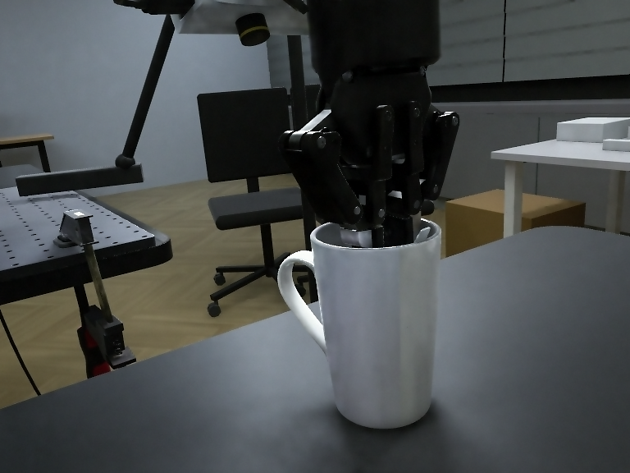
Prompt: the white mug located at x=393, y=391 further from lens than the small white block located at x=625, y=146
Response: No

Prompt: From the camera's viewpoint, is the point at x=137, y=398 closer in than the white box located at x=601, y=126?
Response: Yes

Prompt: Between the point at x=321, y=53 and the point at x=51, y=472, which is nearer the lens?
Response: point at x=321, y=53

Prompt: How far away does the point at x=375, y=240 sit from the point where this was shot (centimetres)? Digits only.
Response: 30.8

